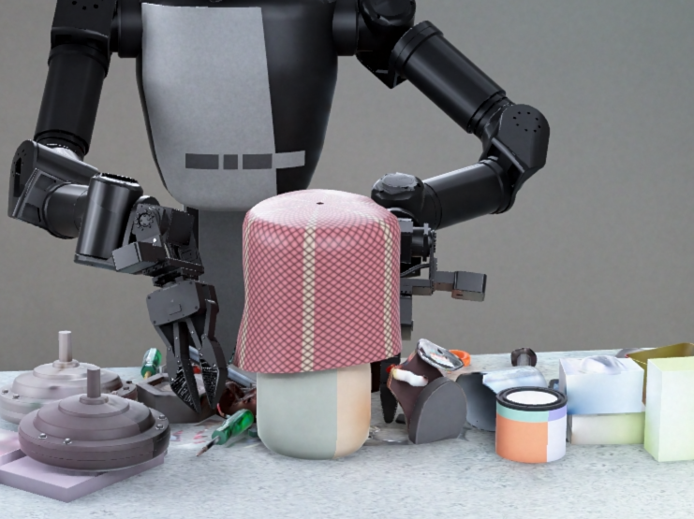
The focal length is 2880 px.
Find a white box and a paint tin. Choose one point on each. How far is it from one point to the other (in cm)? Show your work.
White box: pixel (619, 380), depth: about 385.8 cm
Paint tin: pixel (519, 425), depth: about 380.2 cm
Offset in the image plane: about 15.1 cm
Depth offset = 385.8 - 380.2 = 5.6 cm
Straight-line distance = sqrt(offset in the image plane^2 + depth offset^2) = sqrt(15.1^2 + 5.6^2) = 16.1 cm
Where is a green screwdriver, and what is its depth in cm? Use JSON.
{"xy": [237, 423], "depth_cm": 390.7}
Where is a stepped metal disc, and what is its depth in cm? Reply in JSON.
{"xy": [64, 432], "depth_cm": 369.9}
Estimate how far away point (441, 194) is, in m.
4.126
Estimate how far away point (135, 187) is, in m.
3.952
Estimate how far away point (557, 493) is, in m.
3.700
